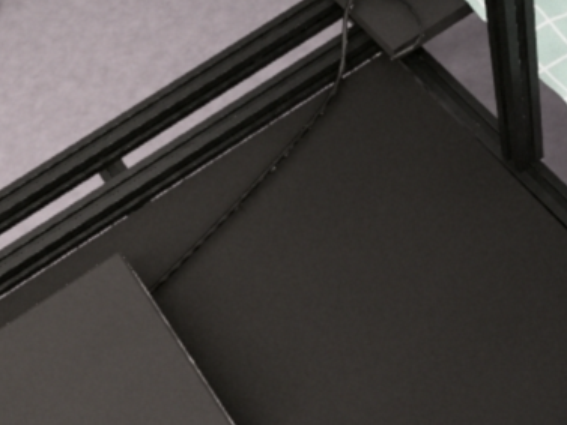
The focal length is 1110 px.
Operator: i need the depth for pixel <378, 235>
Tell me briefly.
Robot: I'd estimate 42.8 inches.
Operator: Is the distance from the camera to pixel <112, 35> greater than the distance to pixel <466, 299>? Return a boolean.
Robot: true
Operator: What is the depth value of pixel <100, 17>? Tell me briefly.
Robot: It's about 94.0 inches away.
